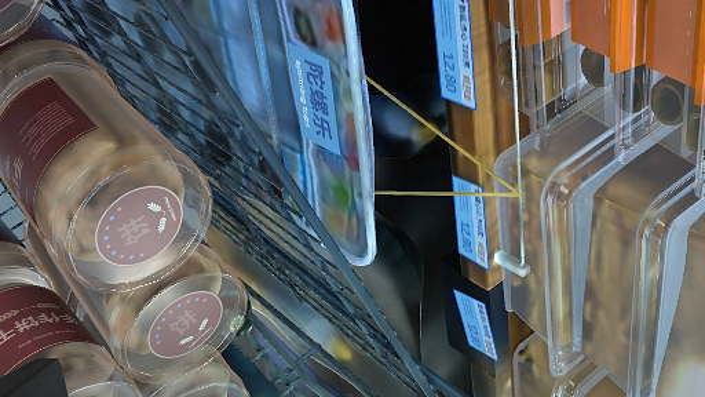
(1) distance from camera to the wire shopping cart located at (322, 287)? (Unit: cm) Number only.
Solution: 80.4
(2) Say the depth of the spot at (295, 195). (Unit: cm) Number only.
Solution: 62.9
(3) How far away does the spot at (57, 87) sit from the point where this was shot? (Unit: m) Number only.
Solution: 0.610
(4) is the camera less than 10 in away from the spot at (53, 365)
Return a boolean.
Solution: True
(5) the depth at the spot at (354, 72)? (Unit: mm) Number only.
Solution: 662
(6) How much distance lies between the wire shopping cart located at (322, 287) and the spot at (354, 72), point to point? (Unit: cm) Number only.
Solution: 23.7
